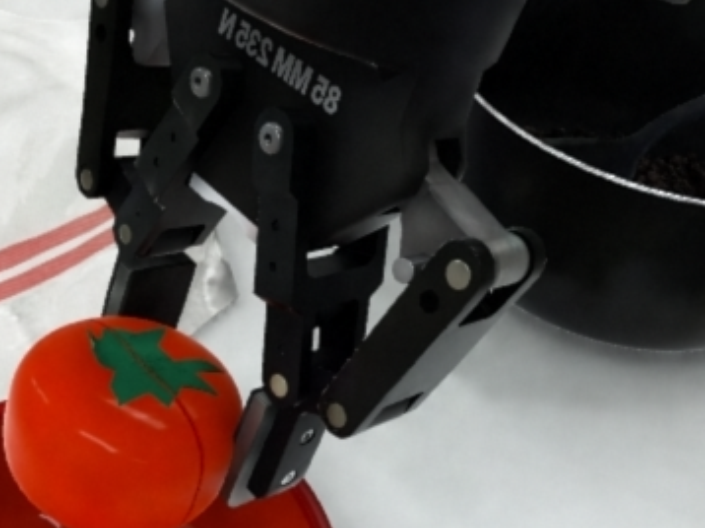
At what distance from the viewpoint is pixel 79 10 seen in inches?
26.77

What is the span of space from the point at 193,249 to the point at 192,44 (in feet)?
0.849

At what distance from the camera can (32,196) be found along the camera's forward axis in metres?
0.469

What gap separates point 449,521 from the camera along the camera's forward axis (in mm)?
388

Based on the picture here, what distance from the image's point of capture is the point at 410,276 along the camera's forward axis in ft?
0.599

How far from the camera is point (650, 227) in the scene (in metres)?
0.414

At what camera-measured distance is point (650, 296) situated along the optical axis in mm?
439

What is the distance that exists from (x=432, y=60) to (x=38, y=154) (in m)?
0.342

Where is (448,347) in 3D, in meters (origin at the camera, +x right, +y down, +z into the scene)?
(0.020, 0.018, 0.192)

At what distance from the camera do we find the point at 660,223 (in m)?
0.411

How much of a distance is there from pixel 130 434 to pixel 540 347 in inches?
11.84

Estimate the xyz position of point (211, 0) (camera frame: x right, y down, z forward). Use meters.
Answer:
(-0.032, -0.059, 0.214)

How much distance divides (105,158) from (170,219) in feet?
0.083

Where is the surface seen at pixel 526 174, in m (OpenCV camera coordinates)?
(0.082, -0.042, 0.433)

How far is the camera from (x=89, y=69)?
0.245 meters

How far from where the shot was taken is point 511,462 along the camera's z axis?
0.415 meters
